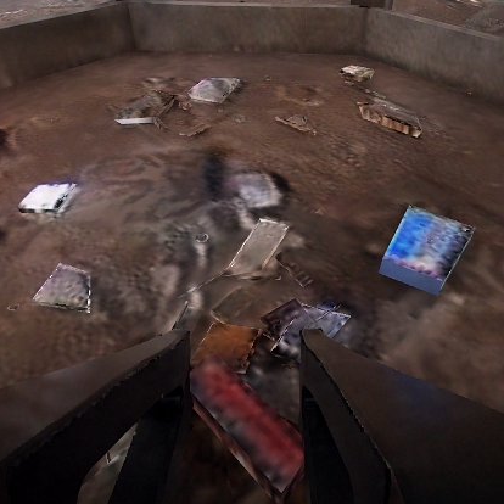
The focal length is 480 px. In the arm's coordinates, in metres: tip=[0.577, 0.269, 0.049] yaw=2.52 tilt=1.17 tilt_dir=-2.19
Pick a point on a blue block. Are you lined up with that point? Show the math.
Blue block: at (434, 250)
Where the gripper would land if lowered straight down: (249, 413)
Error right in the image: about 0.064 m
Error up in the image: about 0.062 m
Image right, in the arm's axes = (cos(yaw), sin(yaw)) = (cos(2.52), sin(2.52)) = (-0.813, 0.582)
Image up, in the arm's axes = (-sin(yaw), cos(yaw)) = (-0.582, -0.813)
Move = error right * image right + error up * image up = 0.064 * (-0.813, 0.582) + 0.062 * (-0.582, -0.813) = (-0.088, -0.013) m
Target = tip + move = (0.577, 0.269) + (-0.088, -0.013) = (0.489, 0.256) m
Distance to move = sqrt((-0.088)^2 + (-0.013)^2) = 0.089 m
Lined up (within 0.02 m)? 0.089 >= 0.02, so no
